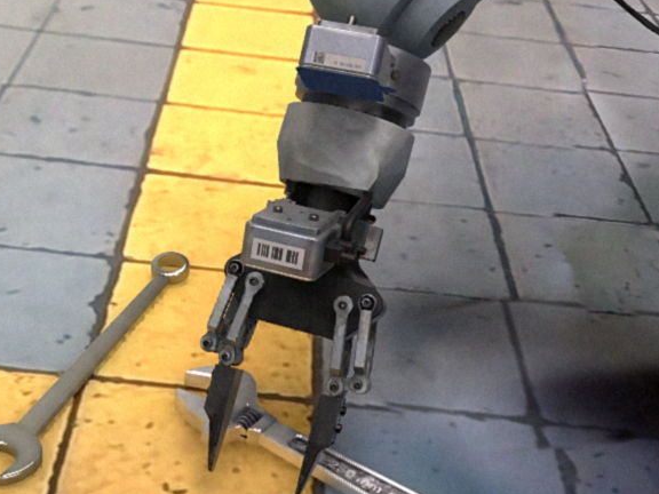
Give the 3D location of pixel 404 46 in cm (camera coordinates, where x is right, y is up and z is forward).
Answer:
(4.2, 11.3, 67.7)

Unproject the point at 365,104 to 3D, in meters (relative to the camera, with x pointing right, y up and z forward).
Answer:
(0.020, 0.079, 0.661)

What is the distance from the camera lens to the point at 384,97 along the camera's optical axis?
2.165 ft

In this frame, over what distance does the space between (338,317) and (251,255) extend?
0.240ft

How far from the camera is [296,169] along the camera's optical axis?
663 mm

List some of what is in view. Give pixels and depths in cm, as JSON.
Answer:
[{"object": "silver open end wrench", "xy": [25, 456], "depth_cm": 69.4}, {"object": "silver adjustable wrench", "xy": [340, 473], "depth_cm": 71.8}]

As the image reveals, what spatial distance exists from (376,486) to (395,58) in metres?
0.25

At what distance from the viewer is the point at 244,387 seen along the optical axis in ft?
2.53

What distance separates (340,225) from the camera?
2.081ft

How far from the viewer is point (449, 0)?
0.66m

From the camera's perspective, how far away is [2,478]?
0.68 meters

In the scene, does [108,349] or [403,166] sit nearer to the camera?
[403,166]

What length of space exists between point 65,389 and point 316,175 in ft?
0.75

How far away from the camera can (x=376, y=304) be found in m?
0.66

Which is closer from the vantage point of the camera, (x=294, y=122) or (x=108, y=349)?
(x=294, y=122)

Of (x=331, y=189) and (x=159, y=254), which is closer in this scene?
(x=331, y=189)

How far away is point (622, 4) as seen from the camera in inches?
35.16
